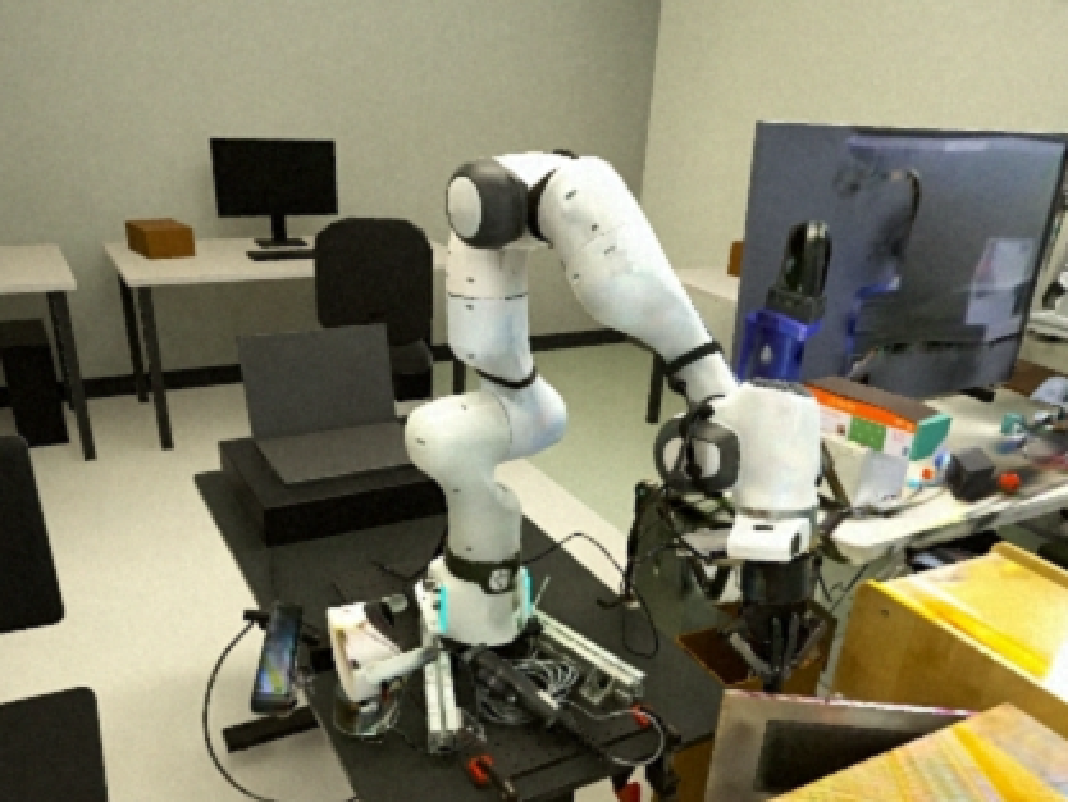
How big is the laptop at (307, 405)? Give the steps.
True size ≈ 32.9 cm
Edge pixels: (248, 415), (393, 391)
Apparent size = √((393 − 248)² + (415 − 391)²) = 147 px
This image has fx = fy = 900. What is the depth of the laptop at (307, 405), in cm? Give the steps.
Depth = focal length × true size / apparent size = 900 × 32.9 / 147 = 201.4 cm
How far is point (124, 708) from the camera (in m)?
2.40
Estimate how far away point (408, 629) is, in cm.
150.8
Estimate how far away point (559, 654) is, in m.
1.44
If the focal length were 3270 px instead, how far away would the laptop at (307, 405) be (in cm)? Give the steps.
Depth = focal length × true size / apparent size = 3270 × 32.9 / 147 = 731.9 cm
